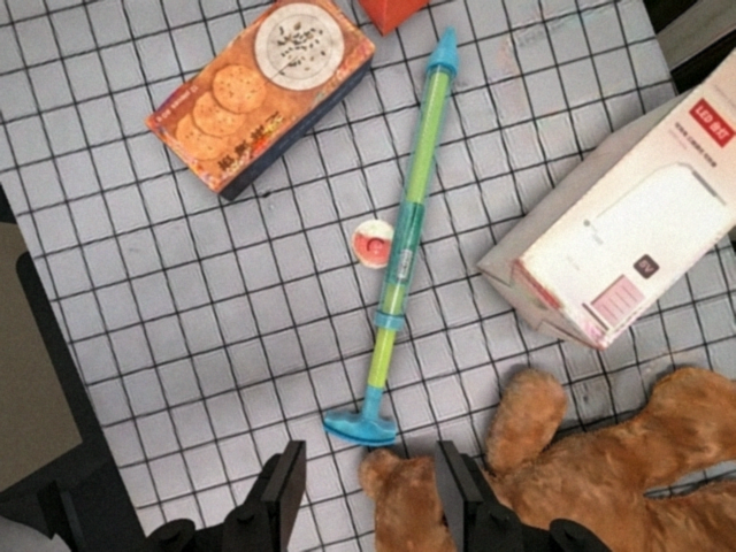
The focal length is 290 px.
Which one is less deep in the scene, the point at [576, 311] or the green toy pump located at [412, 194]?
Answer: The point at [576, 311]
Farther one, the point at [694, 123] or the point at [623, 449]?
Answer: The point at [623, 449]
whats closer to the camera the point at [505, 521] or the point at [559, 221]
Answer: The point at [505, 521]
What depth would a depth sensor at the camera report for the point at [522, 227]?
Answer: Approx. 28.5 centimeters
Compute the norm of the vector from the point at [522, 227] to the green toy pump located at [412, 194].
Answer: Approx. 11.2 centimeters
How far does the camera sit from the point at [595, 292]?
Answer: Approx. 22.7 centimeters
